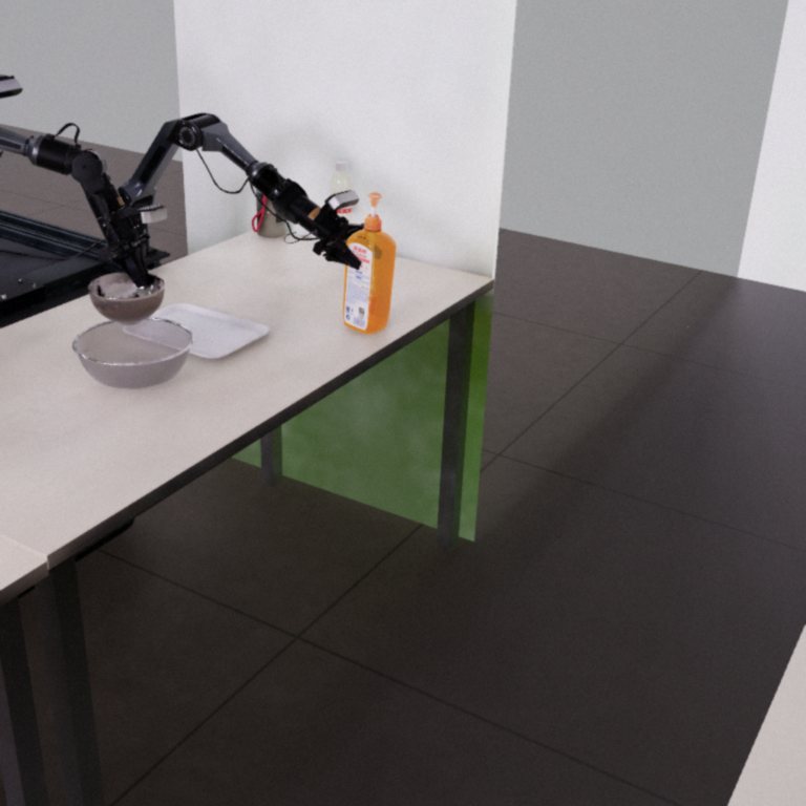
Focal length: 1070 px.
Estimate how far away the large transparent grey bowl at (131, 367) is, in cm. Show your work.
True size ≈ 19.7 cm
Edges: (78, 358), (189, 349)
Size in pixels = √((189 − 78)² + (358 − 349)²) = 111 px
Distance from the camera = focal length × true size / size in pixels = 1070 × 19.7 / 111 = 189.9 cm
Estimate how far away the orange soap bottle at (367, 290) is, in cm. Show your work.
True size ≈ 21.8 cm
Edges: (365, 333), (372, 229)
Size in pixels = √((372 − 365)² + (333 − 229)²) = 104 px
Distance from the camera = focal length × true size / size in pixels = 1070 × 21.8 / 104 = 224.3 cm
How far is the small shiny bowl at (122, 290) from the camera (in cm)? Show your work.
True size ≈ 12.7 cm
Edges: (90, 298), (163, 298)
Size in pixels = 163 − 90 = 73 px
Distance from the camera = focal length × true size / size in pixels = 1070 × 12.7 / 73 = 186.2 cm
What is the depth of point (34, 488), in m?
1.663
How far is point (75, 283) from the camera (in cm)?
247.8
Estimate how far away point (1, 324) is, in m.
2.291
